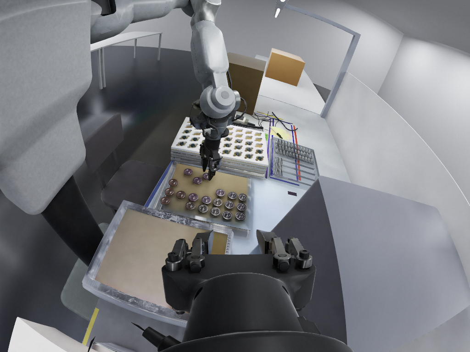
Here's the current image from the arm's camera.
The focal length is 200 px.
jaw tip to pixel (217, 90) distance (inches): 14.8
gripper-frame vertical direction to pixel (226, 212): down
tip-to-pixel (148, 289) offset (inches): left: 7.1 / down: 7.2 / forward: 5.5
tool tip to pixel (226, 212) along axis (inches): 16.3
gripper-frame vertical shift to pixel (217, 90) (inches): up: 10.6
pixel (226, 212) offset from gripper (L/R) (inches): left: 0.6
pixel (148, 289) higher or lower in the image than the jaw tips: lower
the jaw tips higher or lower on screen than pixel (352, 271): higher
